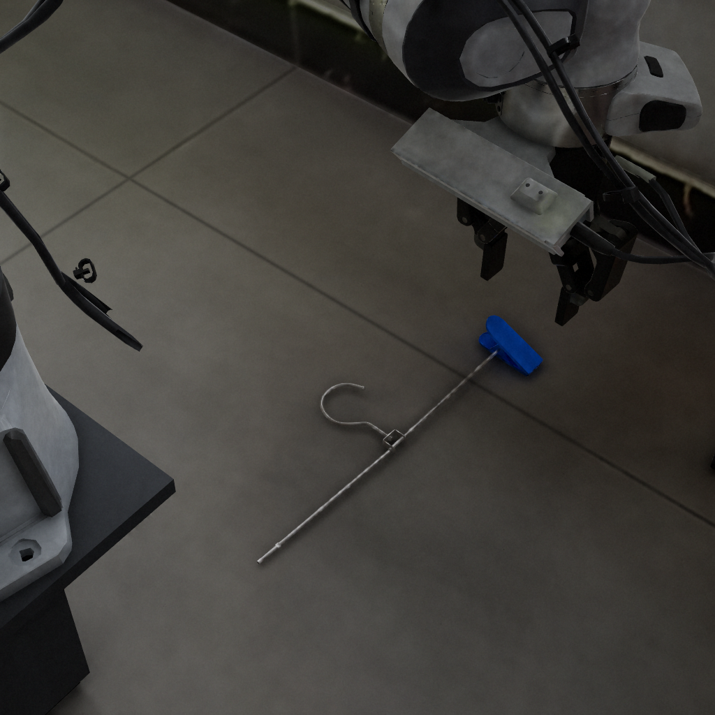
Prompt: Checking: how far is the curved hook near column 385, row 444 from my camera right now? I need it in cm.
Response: 93.5

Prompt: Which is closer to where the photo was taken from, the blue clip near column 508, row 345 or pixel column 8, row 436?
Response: pixel column 8, row 436

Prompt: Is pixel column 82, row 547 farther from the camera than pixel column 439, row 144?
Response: no

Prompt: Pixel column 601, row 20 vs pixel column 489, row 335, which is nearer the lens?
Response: pixel column 601, row 20

